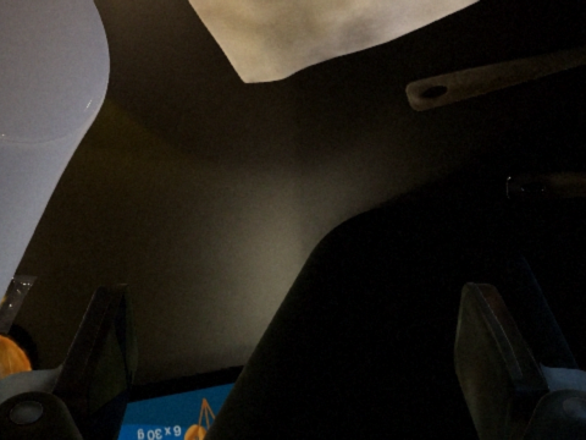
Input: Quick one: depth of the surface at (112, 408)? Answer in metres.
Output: Estimated at 0.134 meters.
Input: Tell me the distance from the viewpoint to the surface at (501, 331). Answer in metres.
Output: Depth: 0.132 meters.
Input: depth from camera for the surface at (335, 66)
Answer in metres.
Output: Roughly 0.421 meters.
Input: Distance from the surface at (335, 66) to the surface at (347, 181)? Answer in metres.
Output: Just about 0.081 meters.
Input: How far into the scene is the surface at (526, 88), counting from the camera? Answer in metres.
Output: The depth is 0.410 meters.
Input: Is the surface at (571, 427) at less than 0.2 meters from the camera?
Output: Yes
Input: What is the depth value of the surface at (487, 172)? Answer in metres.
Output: That's 0.447 meters.
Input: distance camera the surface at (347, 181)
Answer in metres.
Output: Estimated at 0.467 meters.
